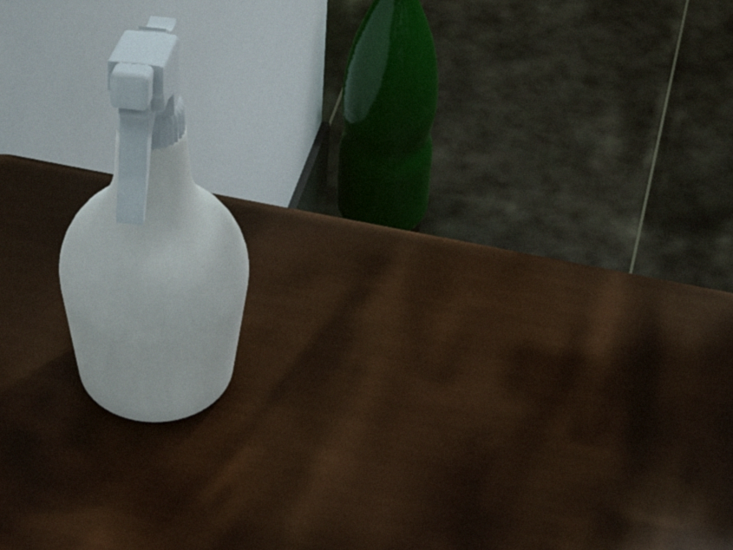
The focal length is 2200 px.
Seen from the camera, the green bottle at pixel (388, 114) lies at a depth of two hundred twenty-eight centimetres.
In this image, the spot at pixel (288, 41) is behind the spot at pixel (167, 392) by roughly one hundred four centimetres.
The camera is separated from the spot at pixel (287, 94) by two hundred fifteen centimetres.
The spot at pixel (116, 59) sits ninety-three centimetres from the camera.
